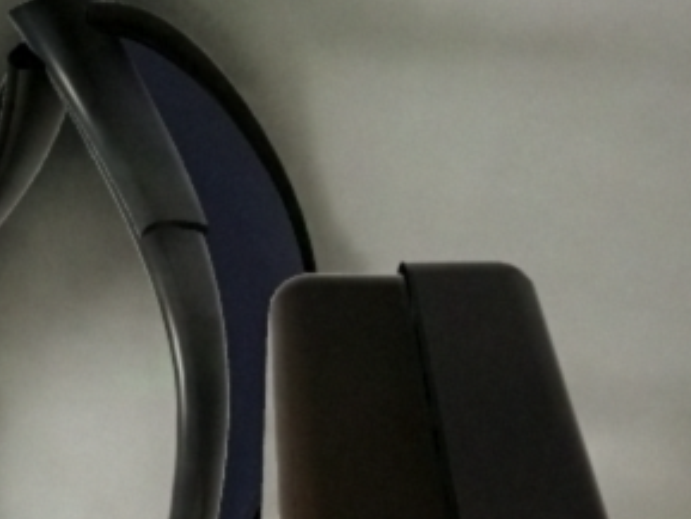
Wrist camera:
Input: How much further from the camera does the dark sunglasses at (233, 230) appear to be than the spot at (410, 398)?
Output: Approximately 89 mm.
Input: Tell me the distance from the viewpoint to the spot at (658, 321).
Output: Approximately 187 mm.
Input: How far from the camera would you say the spot at (3, 218) is?
Output: Approximately 166 mm.
Input: I need to know: is the spot at (479, 347) over 50 mm from the camera? True or false?
Output: True.
Input: Where along the depth axis is the spot at (582, 374), counting from the camera?
Output: Approximately 191 mm.
Input: Is the separation between the spot at (500, 247) and the camera under 130 mm? True or false?
Output: False.
